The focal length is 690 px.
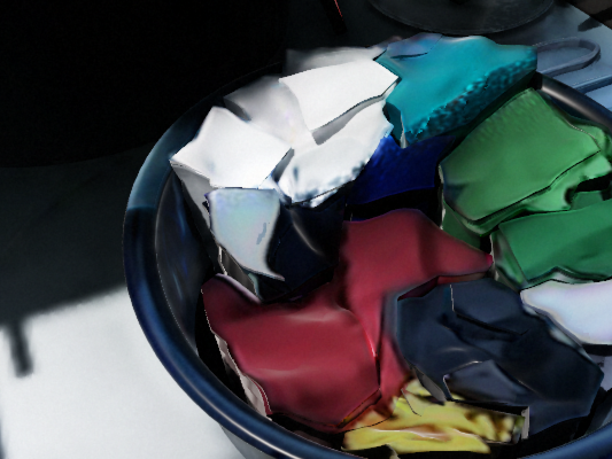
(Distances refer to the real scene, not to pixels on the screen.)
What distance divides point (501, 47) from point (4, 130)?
299mm

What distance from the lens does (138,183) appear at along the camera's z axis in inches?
12.24

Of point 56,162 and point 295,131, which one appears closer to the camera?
point 295,131

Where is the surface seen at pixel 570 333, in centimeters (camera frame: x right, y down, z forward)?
(11.2, 4.4, 28.8)

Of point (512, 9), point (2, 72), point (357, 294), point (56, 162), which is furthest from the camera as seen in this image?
point (512, 9)

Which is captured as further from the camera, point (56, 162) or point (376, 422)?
point (56, 162)

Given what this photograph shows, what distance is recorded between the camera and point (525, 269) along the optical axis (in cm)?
31.0

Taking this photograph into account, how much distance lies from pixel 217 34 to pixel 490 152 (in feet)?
0.674

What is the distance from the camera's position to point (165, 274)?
0.310m

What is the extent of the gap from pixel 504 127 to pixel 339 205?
0.300ft

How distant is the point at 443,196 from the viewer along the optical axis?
1.068 feet

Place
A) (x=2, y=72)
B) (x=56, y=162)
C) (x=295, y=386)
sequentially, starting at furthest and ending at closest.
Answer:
(x=56, y=162) → (x=2, y=72) → (x=295, y=386)

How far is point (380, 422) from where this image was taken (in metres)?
0.277

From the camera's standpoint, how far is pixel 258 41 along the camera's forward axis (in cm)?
49.1

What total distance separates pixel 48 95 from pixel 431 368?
0.277m

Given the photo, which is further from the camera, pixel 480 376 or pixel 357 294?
pixel 357 294

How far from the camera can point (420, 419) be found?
273mm

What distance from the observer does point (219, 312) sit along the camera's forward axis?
0.986 feet

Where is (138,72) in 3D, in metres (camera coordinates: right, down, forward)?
(-0.103, -0.096, 0.425)

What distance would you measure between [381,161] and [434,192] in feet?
0.117

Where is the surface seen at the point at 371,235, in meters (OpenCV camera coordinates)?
(0.032, 0.003, 0.334)

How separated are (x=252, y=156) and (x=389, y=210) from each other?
74 millimetres

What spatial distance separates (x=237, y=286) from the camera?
0.310 meters
